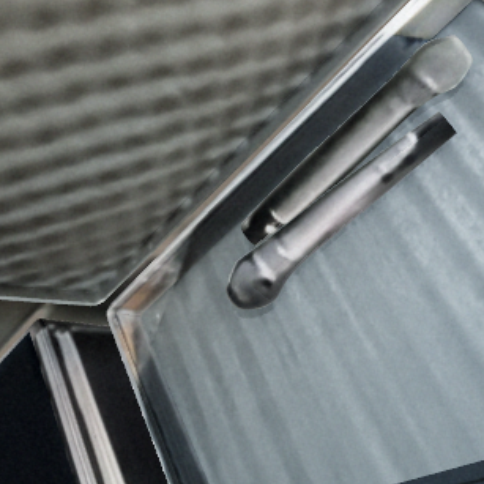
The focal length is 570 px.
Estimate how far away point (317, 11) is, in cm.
49.4
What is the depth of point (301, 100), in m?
0.554
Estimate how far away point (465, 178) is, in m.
0.502
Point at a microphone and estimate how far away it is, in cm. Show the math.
Location: (275, 257)
Opposite edges: (231, 302), (439, 112)
Span in pixels = sqrt((439 - 231)^2 + (302 - 112)^2) = 282 px
Real span: about 26.1 cm
Distance from the camera = focal length * real span / span in pixels = 570 * 26.1 / 282 = 52.8 cm
